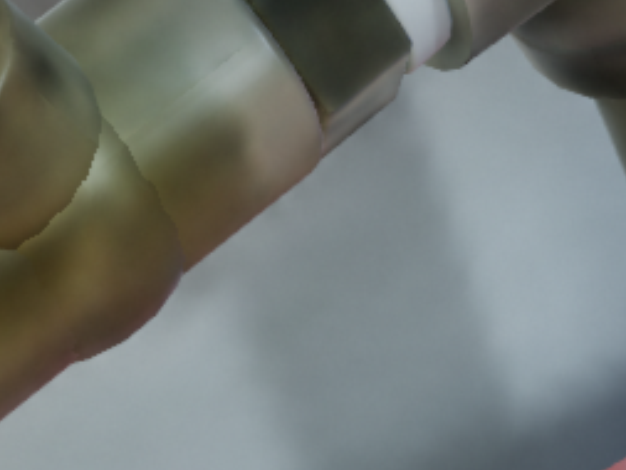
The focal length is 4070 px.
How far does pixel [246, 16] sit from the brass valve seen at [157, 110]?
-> 1.2cm
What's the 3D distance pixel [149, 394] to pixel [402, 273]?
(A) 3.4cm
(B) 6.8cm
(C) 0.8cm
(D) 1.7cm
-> A
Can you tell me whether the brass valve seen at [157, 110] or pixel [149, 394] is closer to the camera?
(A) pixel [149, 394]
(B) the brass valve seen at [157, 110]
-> B
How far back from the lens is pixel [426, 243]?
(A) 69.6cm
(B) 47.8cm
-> B
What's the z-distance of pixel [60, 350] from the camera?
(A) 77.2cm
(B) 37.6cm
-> B
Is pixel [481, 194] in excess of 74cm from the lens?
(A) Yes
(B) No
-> B
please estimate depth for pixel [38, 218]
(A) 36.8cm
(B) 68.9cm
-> A
